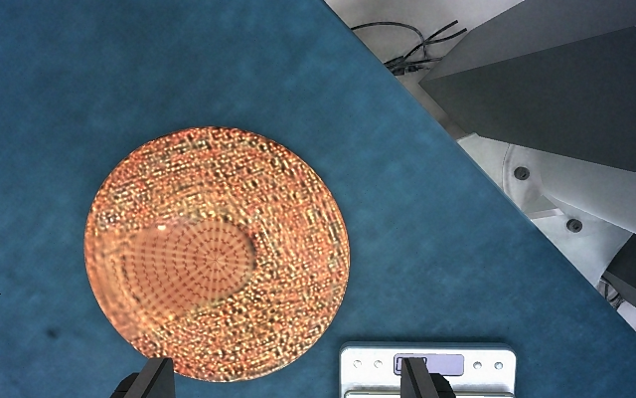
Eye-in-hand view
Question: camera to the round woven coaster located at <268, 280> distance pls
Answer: Looks like 11.3in.

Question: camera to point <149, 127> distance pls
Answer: Looks like 10.9in.

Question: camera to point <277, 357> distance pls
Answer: Looks like 11.6in.

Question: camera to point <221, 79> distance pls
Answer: Looks like 10.7in.

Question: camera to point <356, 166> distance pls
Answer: Looks like 10.9in.

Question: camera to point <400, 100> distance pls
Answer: Looks like 10.6in.

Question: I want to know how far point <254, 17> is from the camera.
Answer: Estimated at 10.4in.

